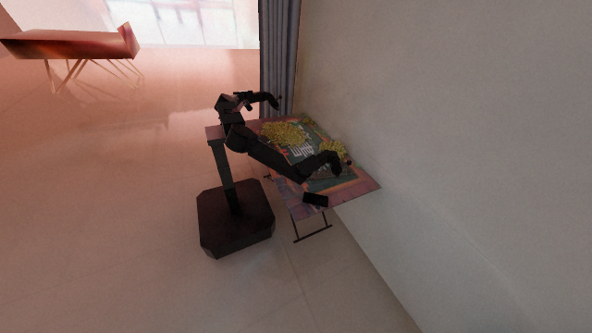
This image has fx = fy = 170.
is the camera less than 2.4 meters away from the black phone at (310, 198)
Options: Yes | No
Yes
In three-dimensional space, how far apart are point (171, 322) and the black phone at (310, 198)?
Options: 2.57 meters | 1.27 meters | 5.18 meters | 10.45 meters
1.27 meters
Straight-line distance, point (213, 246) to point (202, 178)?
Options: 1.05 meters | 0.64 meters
1.05 meters
